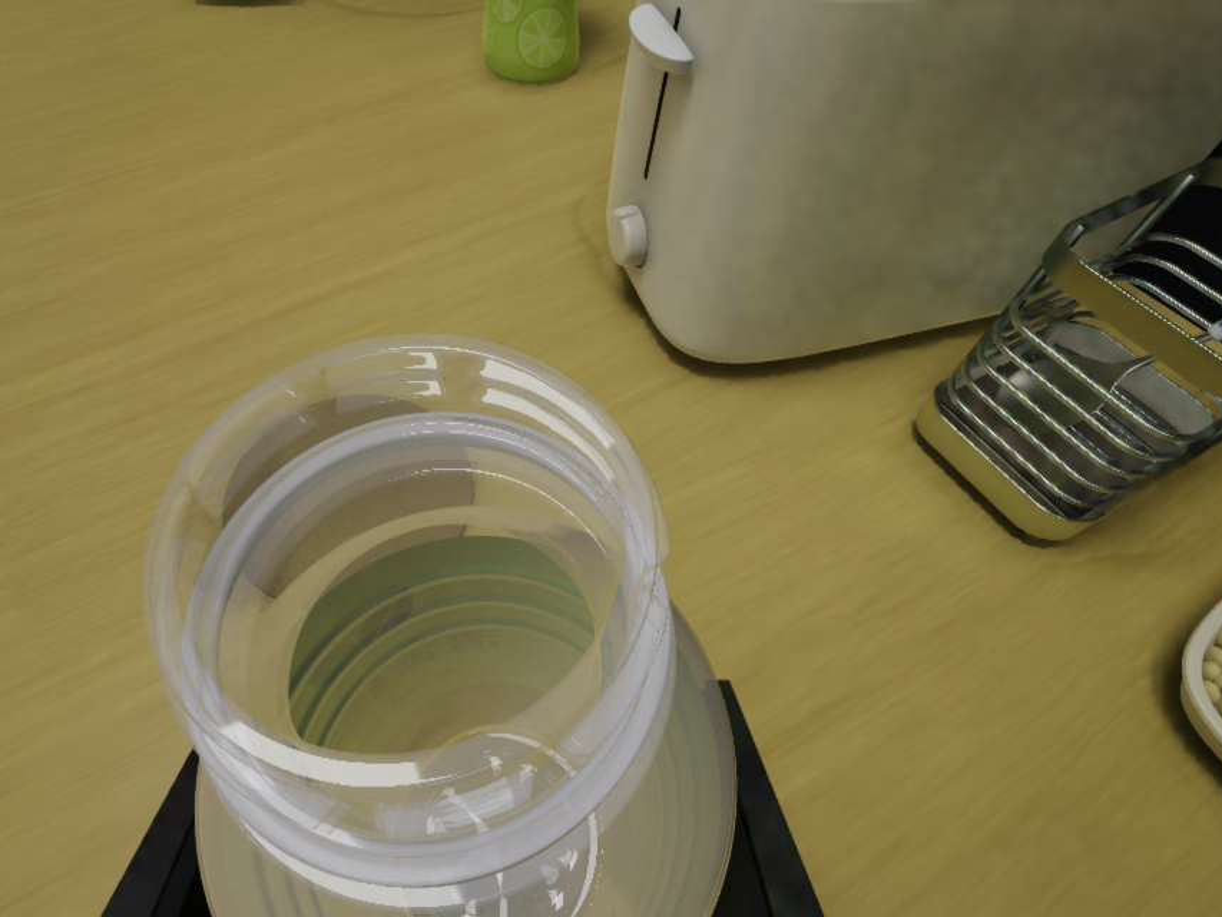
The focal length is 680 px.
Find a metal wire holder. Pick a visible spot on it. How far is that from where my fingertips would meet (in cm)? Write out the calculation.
Where the fingertips would meet: at (481, 728), depth: about 12.4 cm
Metal wire holder: at (994, 456), depth: about 28.2 cm
Forward = object depth - fingertip depth = 28.2 - 12.4 = 15.8 cm
Right of the fingertips: about 20.3 cm
Down from the fingertips: about -5.0 cm
Distance = sqrt(forward^2 + right^2 + down^2) = sqrt(15.8^2 + 20.3^2 + (-5.0)^2) = 26.2 cm
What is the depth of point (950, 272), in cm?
28.1
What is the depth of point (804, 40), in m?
0.193
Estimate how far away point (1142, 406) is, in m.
0.297
